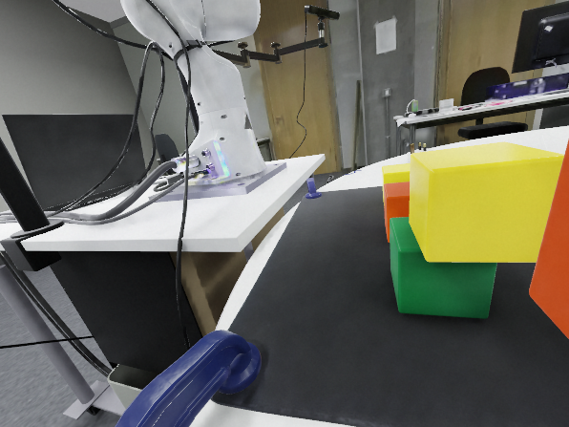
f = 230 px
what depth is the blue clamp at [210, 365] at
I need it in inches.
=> Approximately 4.8 inches.
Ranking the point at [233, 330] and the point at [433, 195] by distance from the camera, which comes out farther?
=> The point at [233, 330].
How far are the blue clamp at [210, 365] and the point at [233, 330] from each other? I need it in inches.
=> Approximately 1.9 inches.
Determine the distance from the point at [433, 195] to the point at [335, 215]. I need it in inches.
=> Approximately 8.9 inches.
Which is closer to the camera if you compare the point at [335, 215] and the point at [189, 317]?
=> The point at [335, 215].
